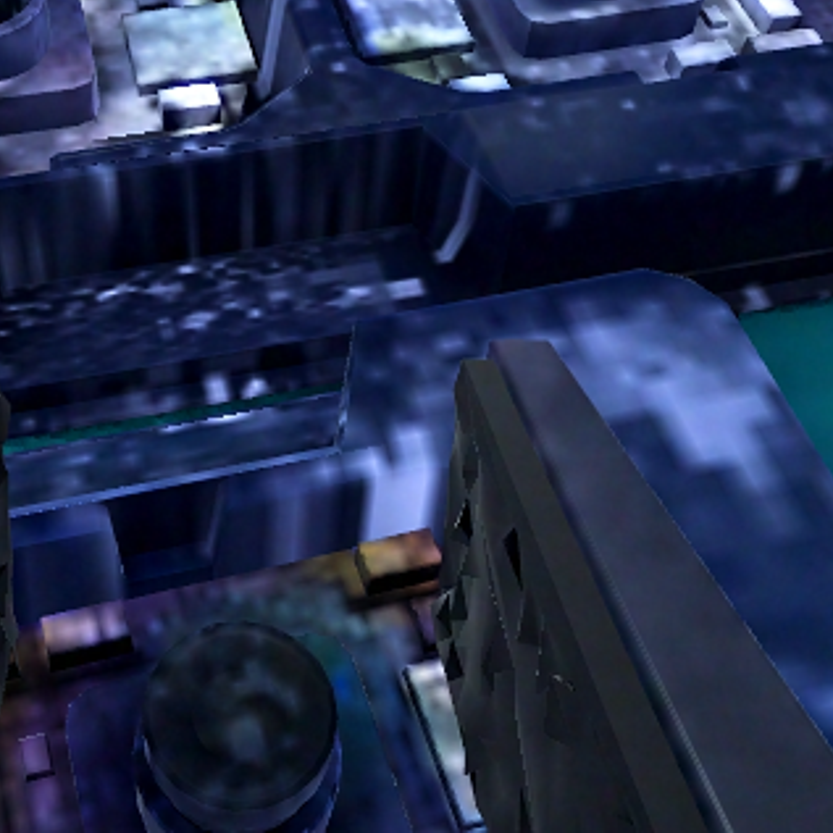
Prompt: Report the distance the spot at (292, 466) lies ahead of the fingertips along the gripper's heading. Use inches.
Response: 1.1 inches

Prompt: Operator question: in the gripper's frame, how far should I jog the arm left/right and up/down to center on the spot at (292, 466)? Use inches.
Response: right: 0.2 inches, down: 0.5 inches

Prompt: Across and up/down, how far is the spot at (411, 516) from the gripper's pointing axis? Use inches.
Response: right: 0.7 inches, down: 0.8 inches

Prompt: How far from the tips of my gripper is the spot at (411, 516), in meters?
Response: 0.041 meters

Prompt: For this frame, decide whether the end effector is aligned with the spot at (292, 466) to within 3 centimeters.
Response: yes

